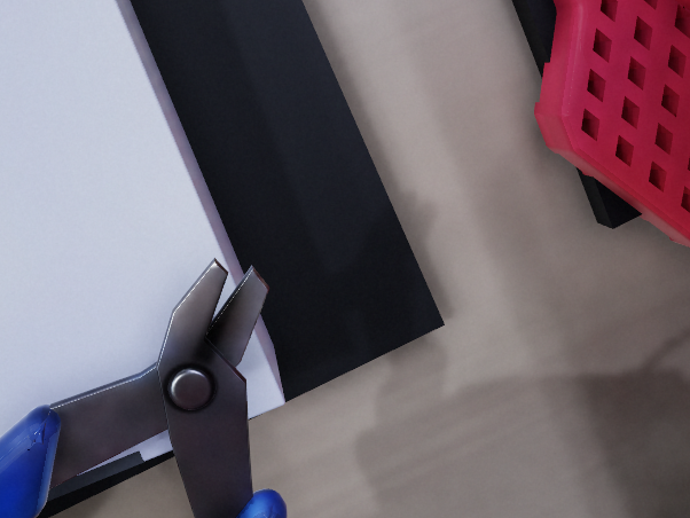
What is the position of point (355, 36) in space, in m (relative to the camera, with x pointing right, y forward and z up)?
(0.003, 0.184, 0.054)

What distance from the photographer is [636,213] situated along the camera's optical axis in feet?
0.650

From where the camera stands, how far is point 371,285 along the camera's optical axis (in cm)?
19.1

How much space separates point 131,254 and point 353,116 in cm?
7.0

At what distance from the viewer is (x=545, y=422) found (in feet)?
0.715

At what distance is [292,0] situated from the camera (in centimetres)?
17.1

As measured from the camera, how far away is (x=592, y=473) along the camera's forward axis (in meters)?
0.225

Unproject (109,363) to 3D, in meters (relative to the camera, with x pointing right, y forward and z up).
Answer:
(-0.047, 0.150, -0.021)

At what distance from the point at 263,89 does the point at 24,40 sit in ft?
0.185

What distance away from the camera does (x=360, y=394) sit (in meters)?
0.207

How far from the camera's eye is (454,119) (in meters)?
0.193

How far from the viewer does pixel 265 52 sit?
173 mm

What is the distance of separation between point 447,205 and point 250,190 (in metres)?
0.052

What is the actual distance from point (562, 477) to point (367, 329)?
7.9cm

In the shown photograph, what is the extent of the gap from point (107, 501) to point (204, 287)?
0.382 feet

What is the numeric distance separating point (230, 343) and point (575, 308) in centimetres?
12.4

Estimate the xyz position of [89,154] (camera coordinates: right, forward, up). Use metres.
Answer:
(-0.047, 0.140, 0.020)

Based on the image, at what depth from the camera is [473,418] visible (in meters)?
0.214
